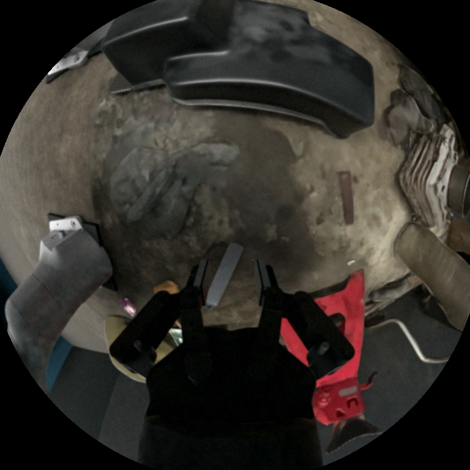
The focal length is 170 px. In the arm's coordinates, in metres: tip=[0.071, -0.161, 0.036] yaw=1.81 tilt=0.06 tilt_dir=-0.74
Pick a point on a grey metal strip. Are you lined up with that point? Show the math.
Grey metal strip: pixel (232, 254)
Where the gripper would land: (236, 225)
Gap right in the picture: about -0.007 m
Gap up in the picture: about -0.045 m
Picture right, in the arm's axes = (cos(yaw), sin(yaw)) = (cos(1.81), sin(1.81)) = (-0.237, 0.972)
Picture up, in the arm's axes = (-sin(yaw), cos(yaw)) = (-0.972, -0.237)
Move = gap right * picture right + gap up * picture up = -0.007 * (-0.237, 0.972) + (-0.045) * (-0.972, -0.237) = (0.045, 0.004) m
Goal = tip + move = (0.071, -0.161) + (0.045, 0.004) = (0.116, -0.157) m
Distance to move = sqrt(0.045^2 + 0.004^2) = 0.045 m
Lined up (within 0.02 m)? 0.045 >= 0.02, so no
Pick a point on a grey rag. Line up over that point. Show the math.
Grey rag: pixel (147, 180)
Where the gripper would land: (236, 225)
Gap right in the picture: about -0.116 m
Gap up in the picture: about 0.068 m
Picture right, in the arm's axes = (cos(yaw), sin(yaw)) = (cos(1.81), sin(1.81)) = (-0.237, 0.972)
Picture up, in the arm's axes = (-sin(yaw), cos(yaw)) = (-0.972, -0.237)
Move = gap right * picture right + gap up * picture up = -0.116 * (-0.237, 0.972) + 0.068 * (-0.972, -0.237) = (-0.039, -0.129) m
Goal = tip + move = (0.071, -0.161) + (-0.039, -0.129) = (0.032, -0.290) m
Distance to move = sqrt((-0.039)^2 + (-0.129)^2) = 0.135 m
Lined up before the move (within 0.02 m)? 0.135 >= 0.02, so no
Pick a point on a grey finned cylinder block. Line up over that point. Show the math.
Grey finned cylinder block: pixel (419, 188)
Where the gripper would land: (236, 225)
Gap right in the picture: about 0.253 m
Gap up in the picture: about 0.093 m
Picture right, in the arm's axes = (cos(yaw), sin(yaw)) = (cos(1.81), sin(1.81)) = (-0.237, 0.972)
Picture up, in the arm's axes = (-sin(yaw), cos(yaw)) = (-0.972, -0.237)
Move = gap right * picture right + gap up * picture up = 0.253 * (-0.237, 0.972) + 0.093 * (-0.972, -0.237) = (-0.150, 0.224) m
Goal = tip + move = (0.071, -0.161) + (-0.150, 0.224) = (-0.079, 0.063) m
Distance to move = sqrt((-0.150)^2 + 0.224^2) = 0.270 m
Lined up before the move (within 0.02 m)? 0.270 >= 0.02, so no
